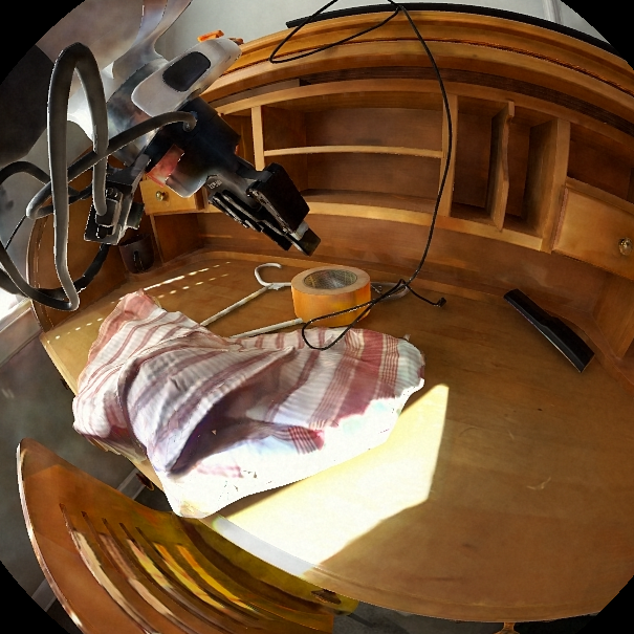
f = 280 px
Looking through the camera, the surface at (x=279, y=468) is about 198 mm away.
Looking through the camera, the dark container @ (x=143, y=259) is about 569 mm away.
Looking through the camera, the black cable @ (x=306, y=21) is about 143 mm away.
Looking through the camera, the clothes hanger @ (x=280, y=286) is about 490 mm away.
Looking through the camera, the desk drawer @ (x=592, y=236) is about 203 mm away.
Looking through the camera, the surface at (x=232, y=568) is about 270 mm away.
